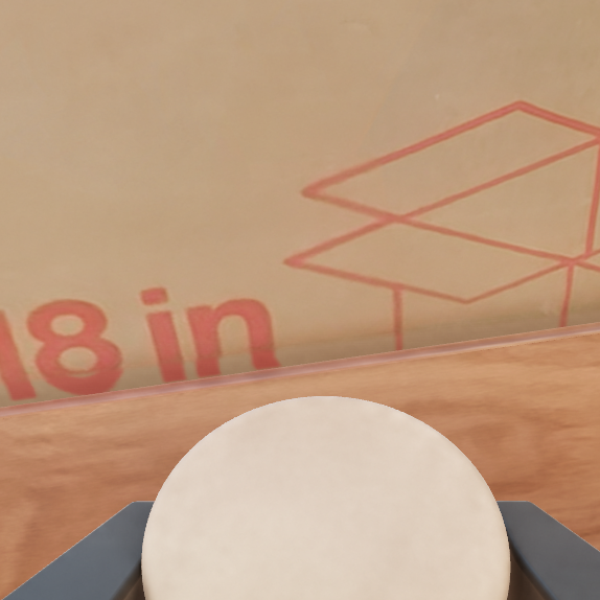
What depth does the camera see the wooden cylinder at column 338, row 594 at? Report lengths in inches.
That's 3.5 in.
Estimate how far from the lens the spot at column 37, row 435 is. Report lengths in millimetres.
That's 284 mm.
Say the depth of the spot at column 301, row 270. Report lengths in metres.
The spot at column 301, row 270 sits about 0.287 m away.
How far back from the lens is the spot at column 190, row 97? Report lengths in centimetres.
Its depth is about 24.8 cm.
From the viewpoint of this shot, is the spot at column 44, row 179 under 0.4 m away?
Yes.
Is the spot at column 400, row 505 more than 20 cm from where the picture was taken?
No.
